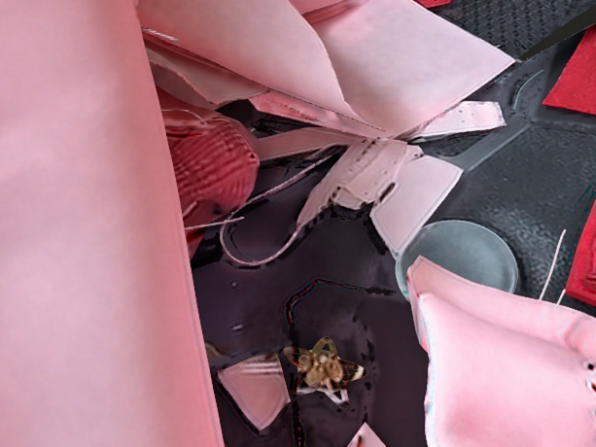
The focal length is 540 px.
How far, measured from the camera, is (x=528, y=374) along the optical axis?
118 millimetres

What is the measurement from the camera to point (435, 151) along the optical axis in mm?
192

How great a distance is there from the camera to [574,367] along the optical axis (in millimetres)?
120

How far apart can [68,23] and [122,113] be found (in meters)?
0.020

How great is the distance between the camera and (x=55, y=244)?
9.5cm

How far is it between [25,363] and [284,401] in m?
0.075

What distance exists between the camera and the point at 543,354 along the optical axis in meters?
0.122

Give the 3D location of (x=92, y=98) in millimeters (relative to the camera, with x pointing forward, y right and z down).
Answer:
(104, -39, -24)

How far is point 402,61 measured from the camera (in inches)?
8.41

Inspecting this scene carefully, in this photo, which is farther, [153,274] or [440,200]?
[440,200]

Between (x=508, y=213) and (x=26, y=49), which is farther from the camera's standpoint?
(x=508, y=213)

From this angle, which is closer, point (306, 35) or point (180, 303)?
point (180, 303)

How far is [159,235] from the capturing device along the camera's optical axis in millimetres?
105

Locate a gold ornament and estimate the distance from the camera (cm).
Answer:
(328, 372), 14.8 cm

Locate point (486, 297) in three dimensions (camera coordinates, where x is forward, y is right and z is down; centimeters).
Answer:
(13.7, 4.8, 1.9)

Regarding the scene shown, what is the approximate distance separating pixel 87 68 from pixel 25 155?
21 mm

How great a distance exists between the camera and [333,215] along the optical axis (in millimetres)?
184

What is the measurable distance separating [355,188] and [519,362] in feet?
0.264

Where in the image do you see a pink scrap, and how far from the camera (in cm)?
(262,392), 15.0 cm
